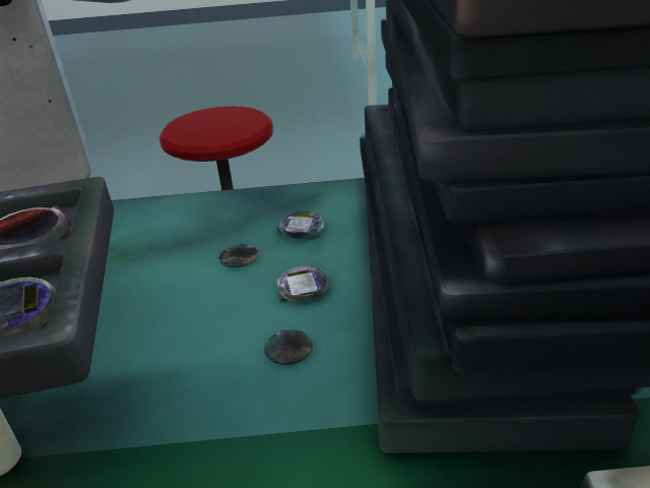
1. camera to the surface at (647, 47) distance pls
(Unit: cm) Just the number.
27.3
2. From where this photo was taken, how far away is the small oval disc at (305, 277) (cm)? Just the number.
52.1
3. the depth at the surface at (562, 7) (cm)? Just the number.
25.8
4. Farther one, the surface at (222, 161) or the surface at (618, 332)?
surface at (222, 161)
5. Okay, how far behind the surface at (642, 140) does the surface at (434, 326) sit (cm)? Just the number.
5.0
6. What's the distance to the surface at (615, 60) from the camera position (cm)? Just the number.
27.6
